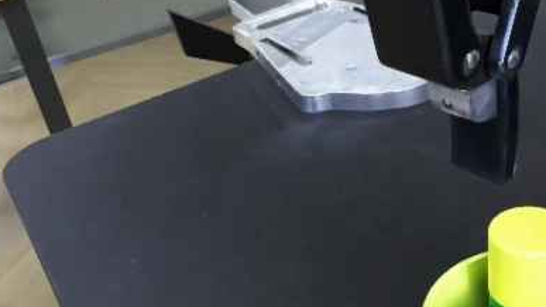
Comparing how far point column 367, row 86 and point column 431, row 217 are from the camera, the farther is point column 367, row 86.
From the viewpoint of this photo, point column 409, row 14 is 0.178 metres away.
From the viewpoint, point column 298, row 27 is farther than point column 282, row 172 by approximately 0.214 metres.
Point column 464, row 49 appears at a camera distance of 0.180 metres.
The straight-line distance between point column 431, row 217 and point column 282, row 172 is 0.133 metres.
